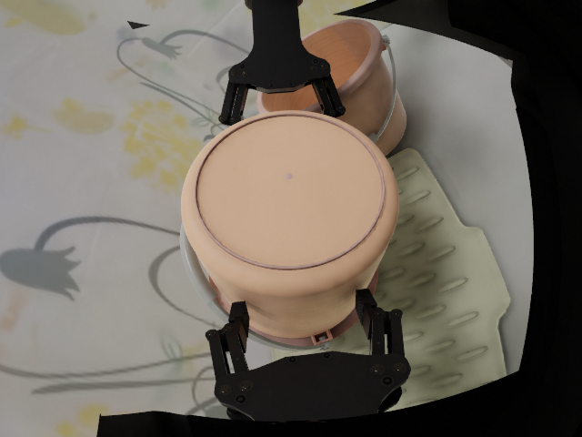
Need depth of the surface at x=503, y=325 from the camera. Round it. Spell it out. -> Twenty centimetres.
Looking at this photo, what's the depth of the peach bucket at pixel x=258, y=190? Round it. Spell it out. -> Seventeen centimetres.
How far is the surface at x=323, y=294 from me, looking through this camera? Round it. Spell it out. -> Fifteen centimetres.
